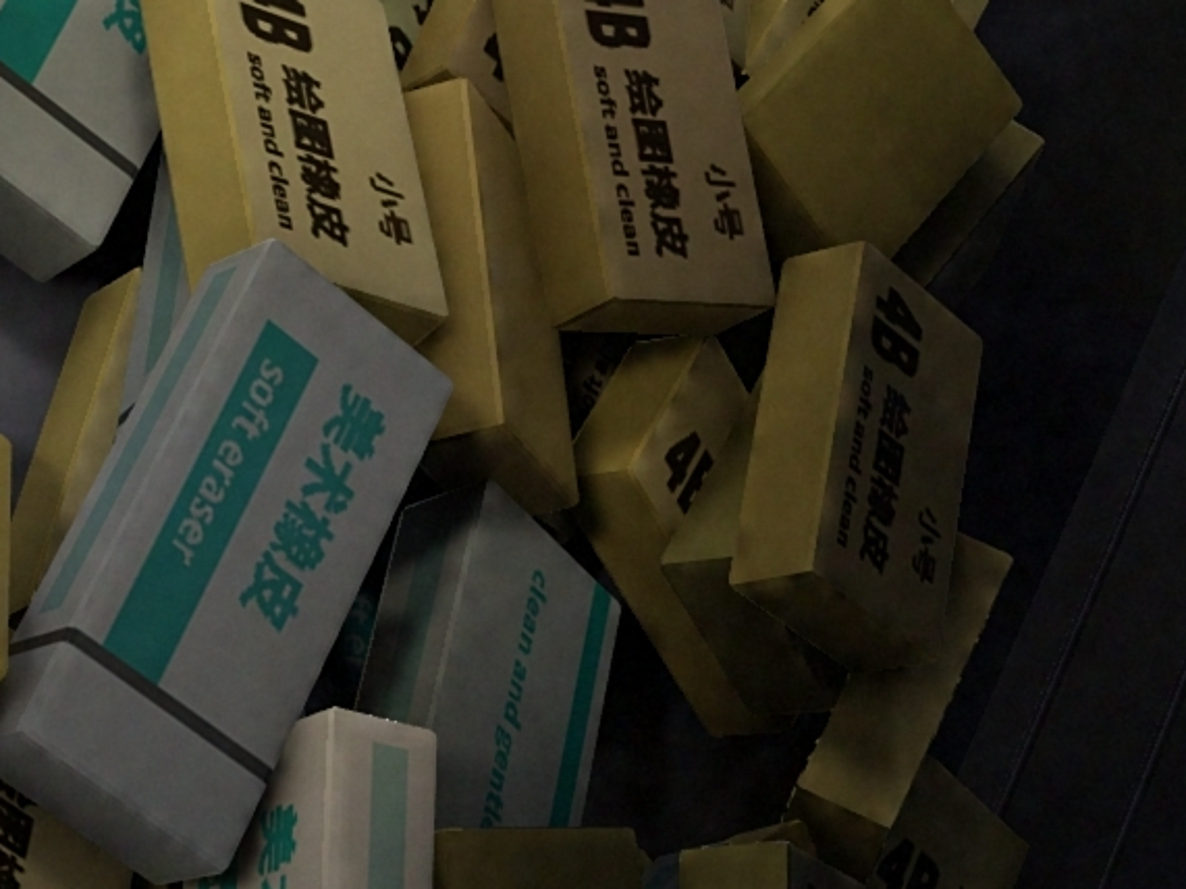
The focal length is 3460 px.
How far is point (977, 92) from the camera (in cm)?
37.1
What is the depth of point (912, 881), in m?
0.365
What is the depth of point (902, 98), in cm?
36.4
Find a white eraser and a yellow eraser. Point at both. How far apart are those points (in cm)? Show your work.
White eraser: at (235, 620), depth: about 28.6 cm
Yellow eraser: at (827, 518), depth: about 33.0 cm
Offset in the image plane: about 5.2 cm
Depth offset = 33.0 - 28.6 = 4.4 cm
Total distance = sqrt(offset in the image plane^2 + depth offset^2) = sqrt(5.2^2 + 4.4^2) = 6.8 cm
